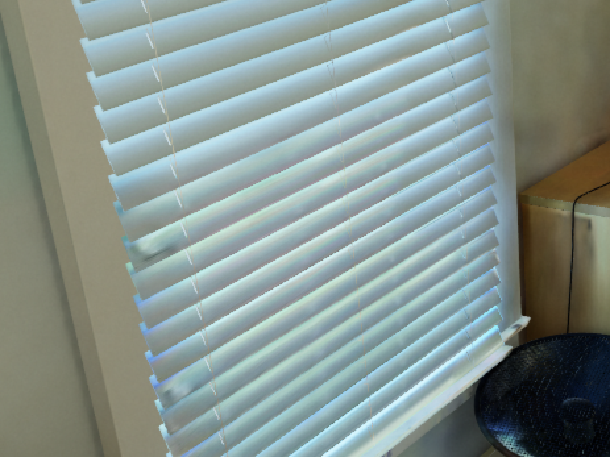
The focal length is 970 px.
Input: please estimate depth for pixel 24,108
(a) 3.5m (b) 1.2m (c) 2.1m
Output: (b)
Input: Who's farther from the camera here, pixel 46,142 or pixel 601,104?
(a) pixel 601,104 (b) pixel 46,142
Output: (a)
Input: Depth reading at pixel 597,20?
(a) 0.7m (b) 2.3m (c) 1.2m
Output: (b)
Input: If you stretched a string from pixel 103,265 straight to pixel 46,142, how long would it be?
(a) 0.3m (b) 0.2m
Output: (b)
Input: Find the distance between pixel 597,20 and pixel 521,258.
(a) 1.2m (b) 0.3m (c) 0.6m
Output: (c)
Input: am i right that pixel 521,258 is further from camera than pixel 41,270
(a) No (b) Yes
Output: (b)
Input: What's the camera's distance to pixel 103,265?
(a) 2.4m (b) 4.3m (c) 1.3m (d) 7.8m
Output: (c)
